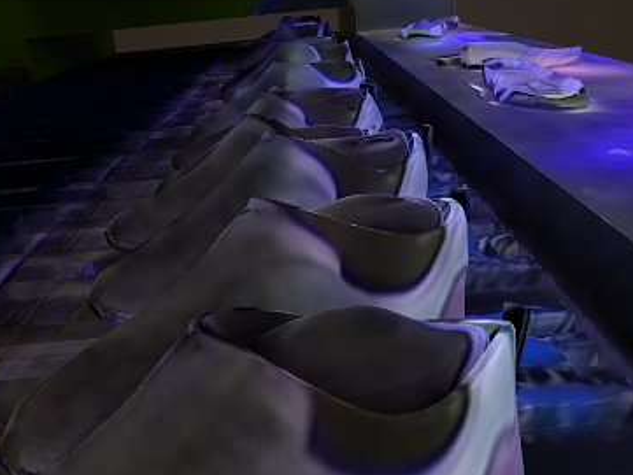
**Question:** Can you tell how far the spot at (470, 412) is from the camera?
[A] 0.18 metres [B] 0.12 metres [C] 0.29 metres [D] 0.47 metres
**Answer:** A

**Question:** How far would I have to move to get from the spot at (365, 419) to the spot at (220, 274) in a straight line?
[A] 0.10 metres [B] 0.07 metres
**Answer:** A

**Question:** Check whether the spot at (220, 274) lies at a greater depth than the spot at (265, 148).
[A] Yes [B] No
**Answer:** B

